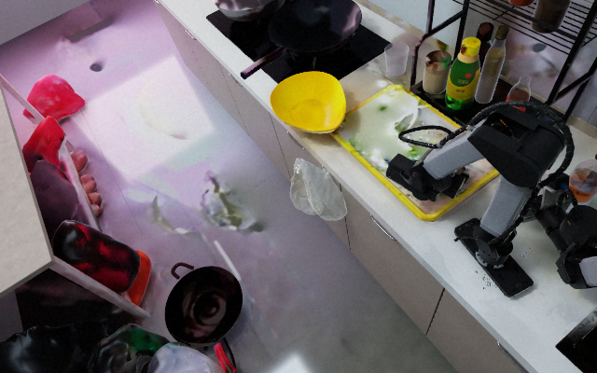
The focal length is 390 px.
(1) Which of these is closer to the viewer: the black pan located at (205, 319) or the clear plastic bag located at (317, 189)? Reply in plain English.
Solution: The clear plastic bag is nearer the lens.
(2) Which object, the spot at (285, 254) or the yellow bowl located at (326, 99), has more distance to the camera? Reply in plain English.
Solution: That would be the spot at (285, 254).
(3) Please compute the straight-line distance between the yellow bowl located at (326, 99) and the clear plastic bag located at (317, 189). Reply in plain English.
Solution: Roughly 0.31 meters.
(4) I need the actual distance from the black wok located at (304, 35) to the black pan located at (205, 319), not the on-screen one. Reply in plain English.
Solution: I'd say 1.27 meters.
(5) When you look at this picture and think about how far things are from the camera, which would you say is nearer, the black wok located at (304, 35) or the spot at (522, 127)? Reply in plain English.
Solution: The spot at (522, 127) is nearer.
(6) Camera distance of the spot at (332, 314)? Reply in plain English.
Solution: Maybe 1.70 meters.
